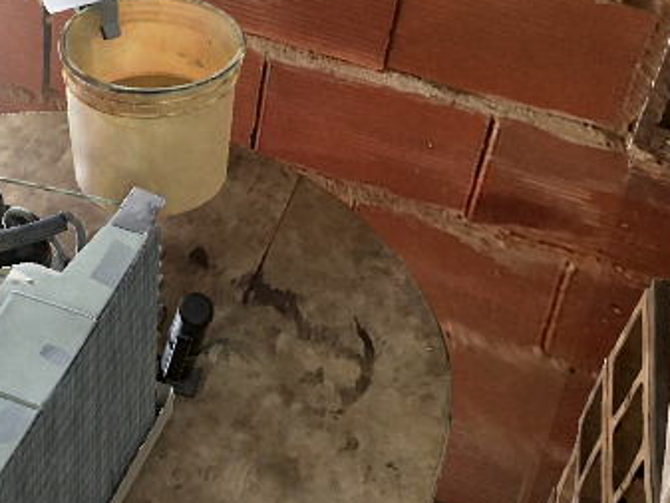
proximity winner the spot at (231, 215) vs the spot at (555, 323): spot at (231, 215)
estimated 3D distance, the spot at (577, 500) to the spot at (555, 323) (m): 0.3
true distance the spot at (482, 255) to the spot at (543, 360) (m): 0.2
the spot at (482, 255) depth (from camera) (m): 2.5
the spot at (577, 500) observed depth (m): 2.4
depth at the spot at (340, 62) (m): 2.3
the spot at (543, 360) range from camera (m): 2.6
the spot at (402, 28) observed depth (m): 2.2
